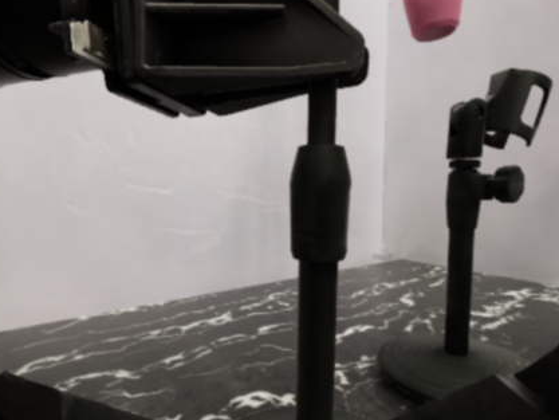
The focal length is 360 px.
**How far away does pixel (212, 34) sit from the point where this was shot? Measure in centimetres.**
approx. 14.2 centimeters

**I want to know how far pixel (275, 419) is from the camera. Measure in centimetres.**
approx. 18.8 centimeters

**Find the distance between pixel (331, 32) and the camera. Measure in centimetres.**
approx. 13.4 centimeters

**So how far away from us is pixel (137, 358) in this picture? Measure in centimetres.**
approx. 29.3 centimeters

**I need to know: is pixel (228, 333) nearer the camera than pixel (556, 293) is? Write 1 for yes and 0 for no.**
1

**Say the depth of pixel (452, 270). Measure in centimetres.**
approx. 25.2 centimeters

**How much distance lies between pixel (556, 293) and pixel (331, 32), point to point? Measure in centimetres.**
approx. 52.1 centimeters

